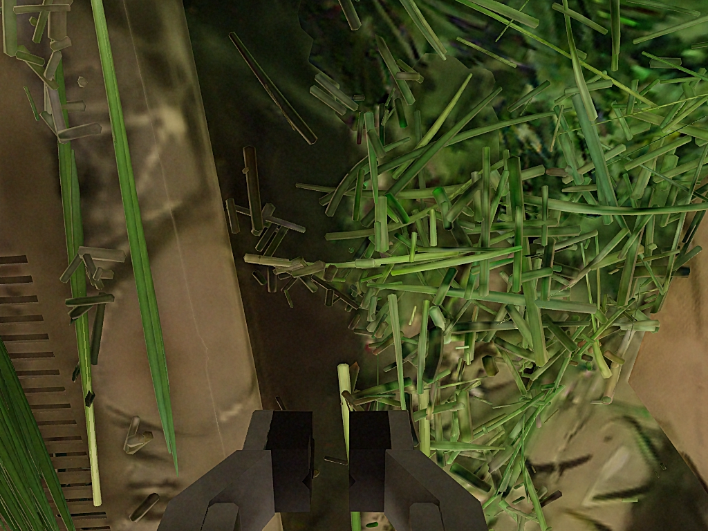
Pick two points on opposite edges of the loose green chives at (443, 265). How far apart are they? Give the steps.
True span ≈ 23.4 cm
Opposite edges: (270, 265), (689, 265)
Span in pixels = 689 - 270 = 419 px
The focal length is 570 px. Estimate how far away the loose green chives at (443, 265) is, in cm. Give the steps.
Depth = focal length × true span / span in pixels = 570 × 23.4 / 419 = 31.8 cm
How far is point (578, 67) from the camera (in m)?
0.271
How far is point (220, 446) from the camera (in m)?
0.323
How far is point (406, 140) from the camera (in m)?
0.300
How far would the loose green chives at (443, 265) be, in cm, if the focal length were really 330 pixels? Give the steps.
Depth = focal length × true span / span in pixels = 330 × 23.4 / 419 = 18.4 cm
